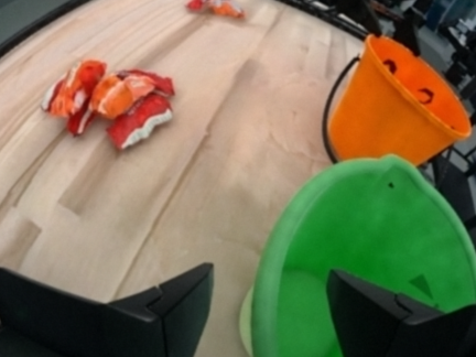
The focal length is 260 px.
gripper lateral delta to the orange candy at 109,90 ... Left: 6.1 inches
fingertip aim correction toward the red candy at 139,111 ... Left: 5.1 inches, then up: 3.5 inches
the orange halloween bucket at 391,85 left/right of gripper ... Right
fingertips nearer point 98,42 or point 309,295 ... Point 309,295
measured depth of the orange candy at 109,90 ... 9.4 inches
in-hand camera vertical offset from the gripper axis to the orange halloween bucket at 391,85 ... Up: 4.5 inches
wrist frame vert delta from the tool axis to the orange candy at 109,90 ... Up: 4.4 inches
